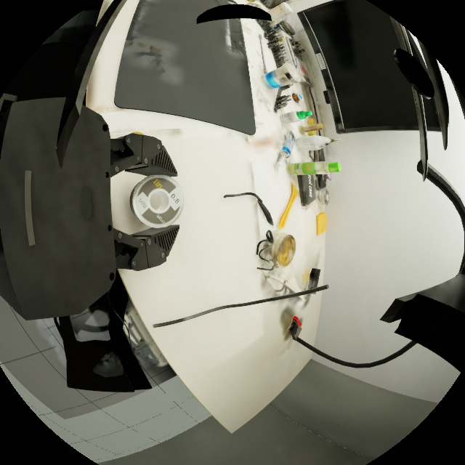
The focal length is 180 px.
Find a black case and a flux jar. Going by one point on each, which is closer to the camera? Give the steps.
Black case: pixel (306, 197), depth ≈ 45.5 cm
Flux jar: pixel (282, 243), depth ≈ 38.0 cm
Comparison: 38.0 < 45.5
Closer: flux jar
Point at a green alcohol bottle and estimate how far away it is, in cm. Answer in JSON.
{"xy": [307, 168], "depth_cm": 37.0}
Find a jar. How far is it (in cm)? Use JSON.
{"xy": [273, 78], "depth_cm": 30.5}
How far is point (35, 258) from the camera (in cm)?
3.2
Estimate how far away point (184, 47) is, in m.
0.200
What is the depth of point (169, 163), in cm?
17.2
